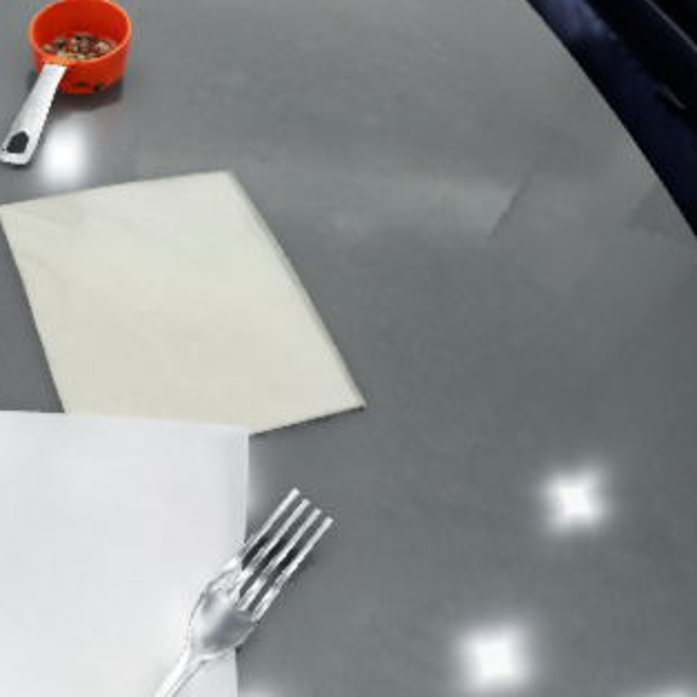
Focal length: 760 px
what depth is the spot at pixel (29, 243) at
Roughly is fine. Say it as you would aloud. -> Thirty-five centimetres.
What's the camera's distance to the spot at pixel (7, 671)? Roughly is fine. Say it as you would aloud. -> Twenty-three centimetres.
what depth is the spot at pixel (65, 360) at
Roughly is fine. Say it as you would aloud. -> Thirty-two centimetres.
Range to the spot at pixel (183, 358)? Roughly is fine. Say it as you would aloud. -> Thirty-four centimetres.
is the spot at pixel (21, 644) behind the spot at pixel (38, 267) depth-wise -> No.
